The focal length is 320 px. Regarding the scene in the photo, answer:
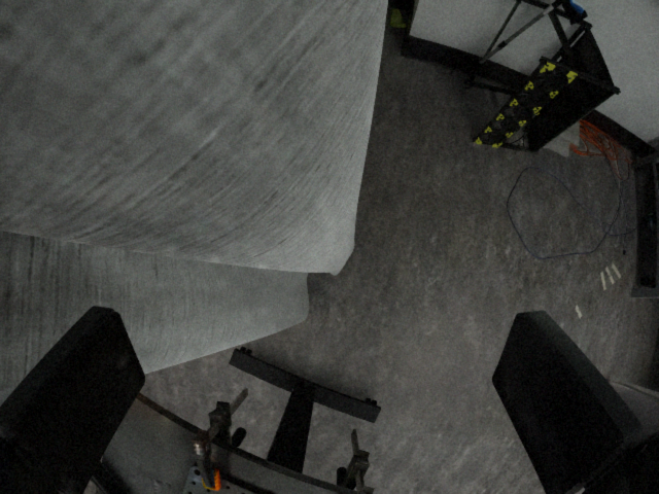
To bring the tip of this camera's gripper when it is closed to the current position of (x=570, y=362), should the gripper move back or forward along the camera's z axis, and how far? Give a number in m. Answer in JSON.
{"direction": "back", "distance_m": 0.033}

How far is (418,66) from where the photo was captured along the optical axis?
136.6cm

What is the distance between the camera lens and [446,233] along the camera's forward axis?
127.6 cm

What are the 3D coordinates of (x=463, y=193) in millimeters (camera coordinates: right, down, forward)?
(591, -233, 1294)

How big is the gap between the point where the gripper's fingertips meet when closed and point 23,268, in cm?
11.1

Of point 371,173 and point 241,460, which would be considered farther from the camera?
point 371,173

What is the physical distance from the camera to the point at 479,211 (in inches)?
50.62

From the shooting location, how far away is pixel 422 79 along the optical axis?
1357mm

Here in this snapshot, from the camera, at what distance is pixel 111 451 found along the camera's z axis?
375 millimetres

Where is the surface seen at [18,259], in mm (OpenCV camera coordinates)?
(-112, 5, 75)

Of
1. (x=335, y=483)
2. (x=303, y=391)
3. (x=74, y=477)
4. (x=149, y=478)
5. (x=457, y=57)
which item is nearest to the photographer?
(x=74, y=477)

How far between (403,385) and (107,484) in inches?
44.25

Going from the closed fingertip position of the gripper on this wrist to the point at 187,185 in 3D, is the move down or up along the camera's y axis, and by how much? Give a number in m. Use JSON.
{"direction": "up", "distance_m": 0.028}

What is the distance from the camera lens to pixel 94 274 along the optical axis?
0.122 meters

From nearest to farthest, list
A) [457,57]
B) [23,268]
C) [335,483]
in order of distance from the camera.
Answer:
[23,268] < [335,483] < [457,57]

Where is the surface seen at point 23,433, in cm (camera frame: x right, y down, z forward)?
(-4.6, 2.8, 2.5)

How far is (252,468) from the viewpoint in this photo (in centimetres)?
37.7

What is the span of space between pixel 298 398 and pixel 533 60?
5.709 feet

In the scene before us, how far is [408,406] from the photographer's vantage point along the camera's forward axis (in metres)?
1.199

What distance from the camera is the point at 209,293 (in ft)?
0.909

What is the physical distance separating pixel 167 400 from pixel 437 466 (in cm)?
128.2

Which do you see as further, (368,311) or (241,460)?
(368,311)

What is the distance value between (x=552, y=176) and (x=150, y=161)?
1.751m

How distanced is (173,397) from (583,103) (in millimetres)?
2141

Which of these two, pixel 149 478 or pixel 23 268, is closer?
pixel 23 268

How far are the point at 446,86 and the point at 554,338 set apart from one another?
1626mm

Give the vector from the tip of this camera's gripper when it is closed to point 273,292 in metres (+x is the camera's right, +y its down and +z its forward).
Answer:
(-0.103, 0.068, 0.511)
